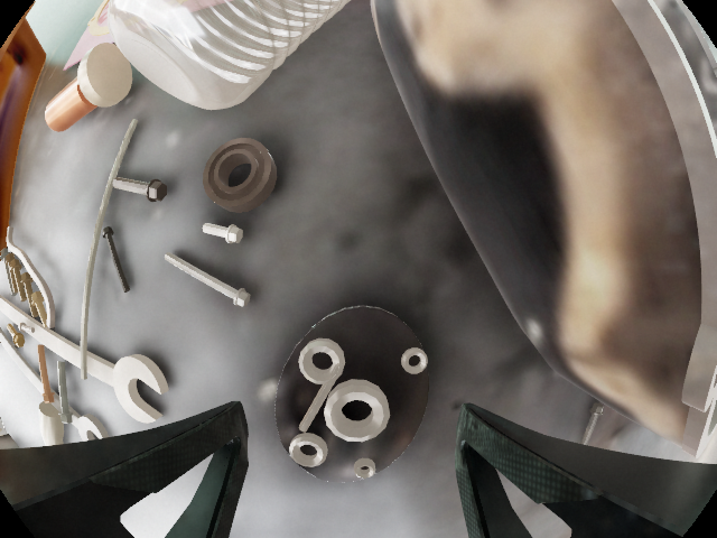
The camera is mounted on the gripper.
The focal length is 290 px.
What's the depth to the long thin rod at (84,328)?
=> approx. 9.4 centimetres
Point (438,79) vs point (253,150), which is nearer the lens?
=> point (438,79)
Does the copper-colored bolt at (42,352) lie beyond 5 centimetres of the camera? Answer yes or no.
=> yes
